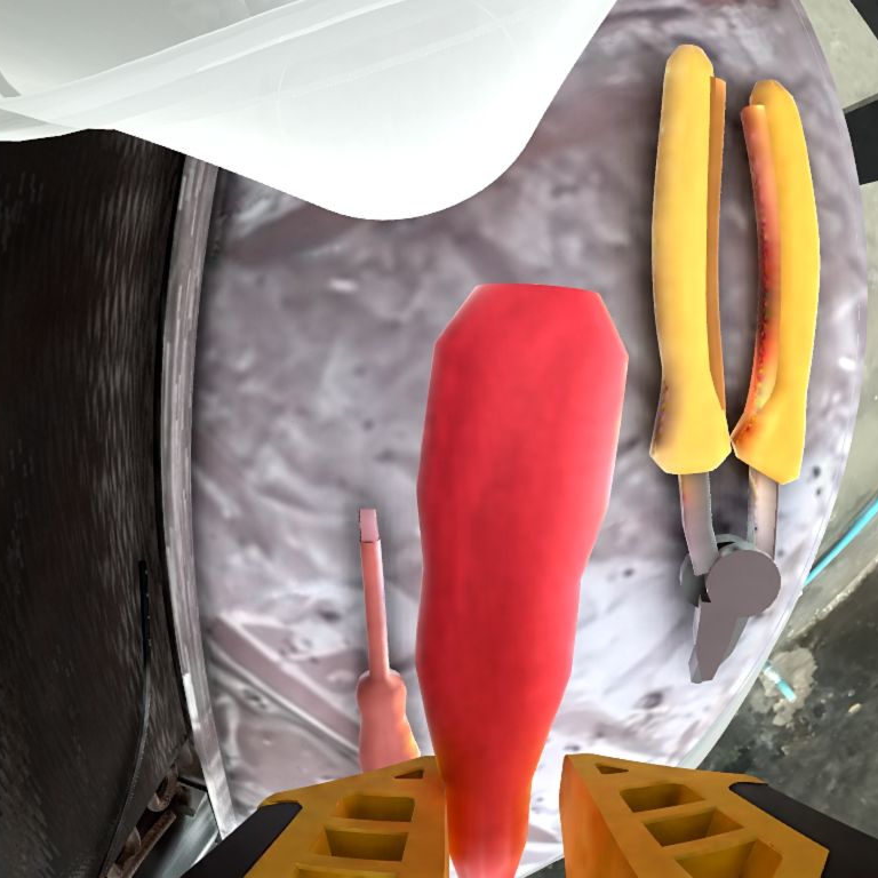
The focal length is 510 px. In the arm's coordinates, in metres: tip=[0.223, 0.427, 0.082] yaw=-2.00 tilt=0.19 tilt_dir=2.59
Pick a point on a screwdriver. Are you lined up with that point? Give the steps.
Screwdriver: at (381, 705)
Spot straight below the gripper: (493, 566)
Error right in the picture ≈ -0.039 m
Error up in the picture ≈ -0.047 m
Picture right, in the arm's axes = (cos(yaw), sin(yaw)) = (cos(-2.00), sin(-2.00)) = (-0.416, -0.909)
Picture up, in the arm's axes = (-sin(yaw), cos(yaw)) = (0.909, -0.416)
Move = error right × picture right + error up × picture up = -0.039 × (-0.416, -0.909) + (-0.047) × (0.909, -0.416) = (-0.026, 0.055) m
New position = tip + move = (0.223, 0.427) + (-0.026, 0.055) = (0.197, 0.482) m
Length of the move = √((-0.026)² + 0.055²) = 0.061 m
Lined up (within 0.02 m)? 0.061 ≥ 0.02, so no
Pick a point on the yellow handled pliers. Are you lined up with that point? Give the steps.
Yellow handled pliers: at (695, 399)
Spot straight below the gripper: (493, 566)
Error right in the picture ≈ 0.057 m
Error up in the picture ≈ 0.062 m
Picture right, in the arm's axes = (cos(yaw), sin(yaw)) = (cos(-2.00), sin(-2.00)) = (-0.416, -0.909)
Picture up, in the arm's axes = (-sin(yaw), cos(yaw)) = (0.909, -0.416)
Move = error right × picture right + error up × picture up = 0.057 × (-0.416, -0.909) + 0.062 × (0.909, -0.416) = (0.033, -0.078) m
New position = tip + move = (0.223, 0.427) + (0.033, -0.078) = (0.256, 0.349) m
Length of the move = √(0.033² + (-0.078)²) = 0.085 m
Lined up (within 0.02 m)? 0.085 ≥ 0.02, so no
